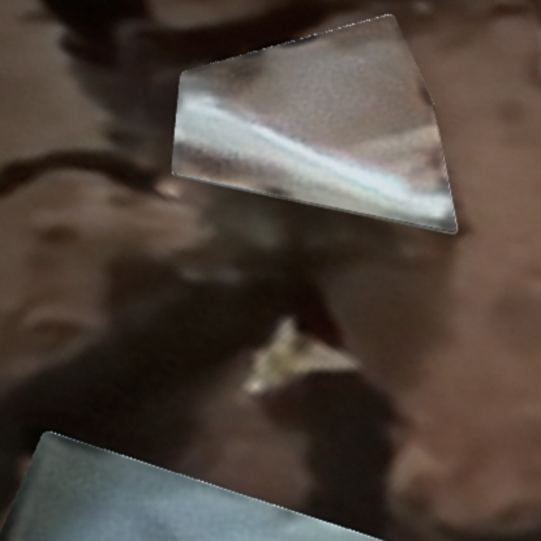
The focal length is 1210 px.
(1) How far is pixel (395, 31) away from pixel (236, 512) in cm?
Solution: 18.5 centimeters
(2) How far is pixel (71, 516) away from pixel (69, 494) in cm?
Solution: 0.7 centimeters
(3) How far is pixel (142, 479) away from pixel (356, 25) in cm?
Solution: 18.3 centimeters
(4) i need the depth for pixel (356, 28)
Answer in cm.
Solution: 43.2 centimeters
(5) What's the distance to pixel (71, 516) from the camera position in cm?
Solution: 34.2 centimeters
